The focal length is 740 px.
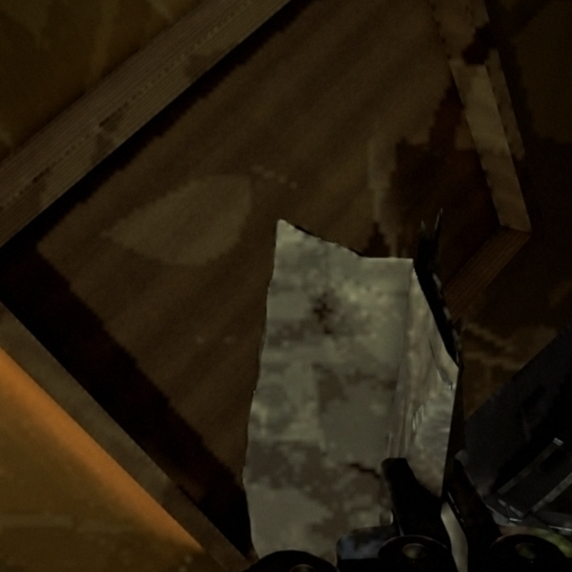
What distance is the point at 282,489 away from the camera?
21.0cm

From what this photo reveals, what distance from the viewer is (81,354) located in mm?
224

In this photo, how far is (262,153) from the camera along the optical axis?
0.245 m

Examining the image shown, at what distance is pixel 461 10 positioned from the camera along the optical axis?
0.266 m

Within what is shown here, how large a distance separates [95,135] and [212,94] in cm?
5.1

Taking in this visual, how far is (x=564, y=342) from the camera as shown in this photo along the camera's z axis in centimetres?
94.3

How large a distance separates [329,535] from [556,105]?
0.243m

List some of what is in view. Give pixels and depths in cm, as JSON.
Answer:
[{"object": "thin rectangular sheet", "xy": [340, 374], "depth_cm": 18.2}, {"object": "wooden tray", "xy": [488, 261], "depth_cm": 32.9}]

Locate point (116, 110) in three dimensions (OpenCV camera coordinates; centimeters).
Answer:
(-4.4, -4.6, 19.1)

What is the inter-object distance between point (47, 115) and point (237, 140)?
2.38 inches

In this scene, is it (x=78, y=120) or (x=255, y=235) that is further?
(x=255, y=235)

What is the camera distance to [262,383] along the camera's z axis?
19.3 cm

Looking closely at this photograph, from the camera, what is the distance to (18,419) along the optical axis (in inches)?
8.87

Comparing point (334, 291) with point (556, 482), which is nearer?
point (334, 291)

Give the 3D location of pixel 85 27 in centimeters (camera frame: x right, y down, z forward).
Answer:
(-5.6, -7.2, 20.5)

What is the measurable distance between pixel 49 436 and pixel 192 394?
4.9 cm

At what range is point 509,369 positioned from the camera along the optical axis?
39.9 centimetres

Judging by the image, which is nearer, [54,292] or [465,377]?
[54,292]
